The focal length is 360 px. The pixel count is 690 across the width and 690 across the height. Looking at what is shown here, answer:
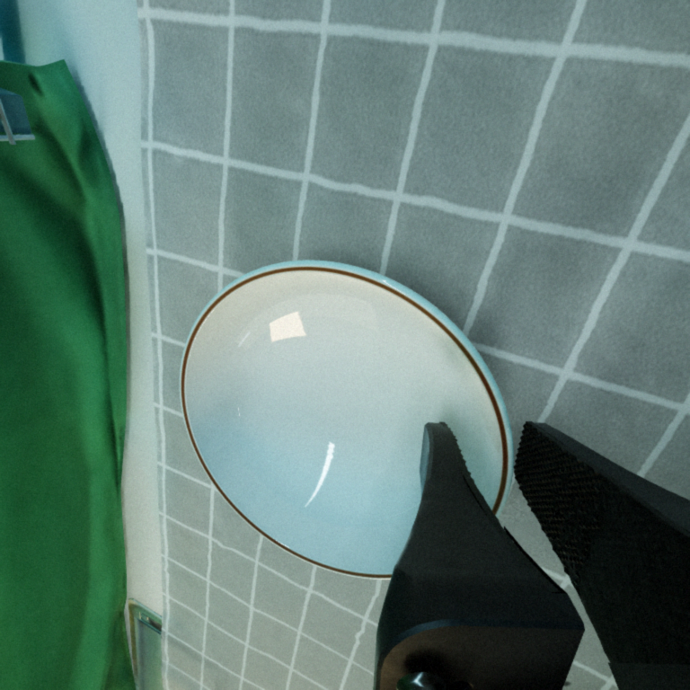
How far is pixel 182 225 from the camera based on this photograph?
16.9 centimetres

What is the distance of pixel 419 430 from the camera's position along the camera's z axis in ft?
0.497

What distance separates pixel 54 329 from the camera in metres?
0.186

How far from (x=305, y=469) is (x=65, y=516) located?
19.0 centimetres

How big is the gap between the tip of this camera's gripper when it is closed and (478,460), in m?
0.013

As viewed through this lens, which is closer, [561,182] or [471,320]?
[561,182]

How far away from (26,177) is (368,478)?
0.675ft

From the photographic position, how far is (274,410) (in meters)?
0.172

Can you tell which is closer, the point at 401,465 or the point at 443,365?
the point at 443,365

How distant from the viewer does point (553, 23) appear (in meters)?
0.104

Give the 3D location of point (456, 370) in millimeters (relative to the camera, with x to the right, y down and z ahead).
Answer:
(40, 9, 126)

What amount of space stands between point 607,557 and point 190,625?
0.343 meters

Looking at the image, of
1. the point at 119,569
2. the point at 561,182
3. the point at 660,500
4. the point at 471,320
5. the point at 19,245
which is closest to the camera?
the point at 660,500

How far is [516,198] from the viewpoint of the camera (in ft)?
0.398

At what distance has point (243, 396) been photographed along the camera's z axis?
167 mm

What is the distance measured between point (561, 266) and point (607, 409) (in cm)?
5.7

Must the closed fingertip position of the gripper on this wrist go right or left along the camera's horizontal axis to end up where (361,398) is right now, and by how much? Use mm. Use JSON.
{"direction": "left", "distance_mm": 38}

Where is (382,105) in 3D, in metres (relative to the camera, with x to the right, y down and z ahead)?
(0.013, -0.084, 0.126)

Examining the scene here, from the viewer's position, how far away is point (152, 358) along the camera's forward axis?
0.211 meters

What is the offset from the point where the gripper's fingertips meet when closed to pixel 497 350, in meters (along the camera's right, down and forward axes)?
(0.014, -0.031, 0.022)

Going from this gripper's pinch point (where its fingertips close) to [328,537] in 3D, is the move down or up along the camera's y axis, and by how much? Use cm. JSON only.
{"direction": "down", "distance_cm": 5.2}

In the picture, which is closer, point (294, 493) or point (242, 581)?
point (294, 493)

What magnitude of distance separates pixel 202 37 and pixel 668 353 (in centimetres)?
20.7

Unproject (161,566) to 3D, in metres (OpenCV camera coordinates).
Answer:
(-0.147, 0.177, 0.286)

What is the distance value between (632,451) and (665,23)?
13.4cm

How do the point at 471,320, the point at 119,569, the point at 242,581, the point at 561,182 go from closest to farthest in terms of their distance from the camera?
the point at 561,182 → the point at 471,320 → the point at 242,581 → the point at 119,569

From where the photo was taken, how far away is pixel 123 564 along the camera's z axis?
29.8cm
